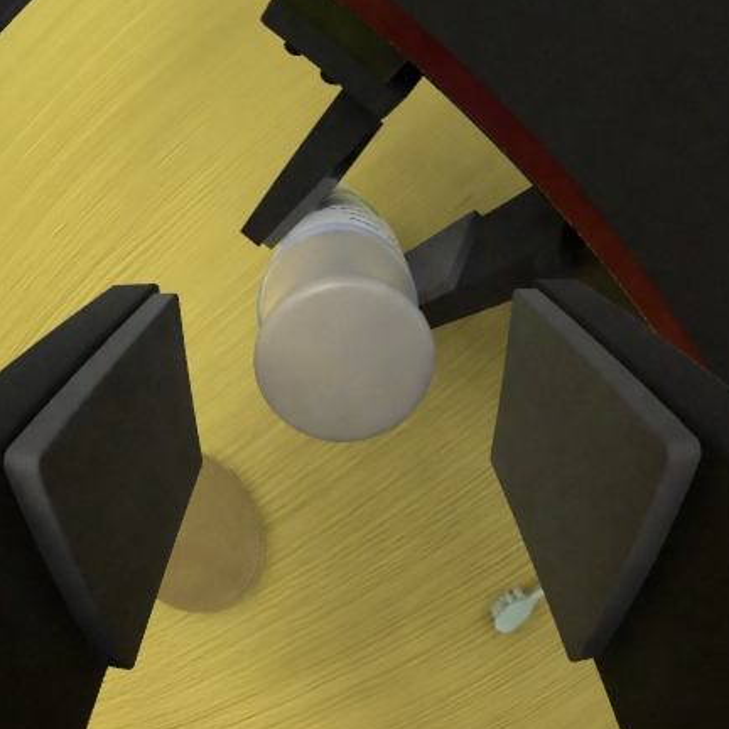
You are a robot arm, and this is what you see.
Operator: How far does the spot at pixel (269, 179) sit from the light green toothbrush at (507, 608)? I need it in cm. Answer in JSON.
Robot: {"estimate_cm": 25.4}
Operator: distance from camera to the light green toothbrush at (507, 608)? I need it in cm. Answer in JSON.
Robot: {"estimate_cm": 22.1}
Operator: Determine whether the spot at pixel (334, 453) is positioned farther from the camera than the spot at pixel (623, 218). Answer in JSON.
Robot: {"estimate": true}
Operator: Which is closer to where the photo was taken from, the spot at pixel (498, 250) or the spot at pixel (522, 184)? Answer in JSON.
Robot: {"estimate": "spot at pixel (498, 250)"}
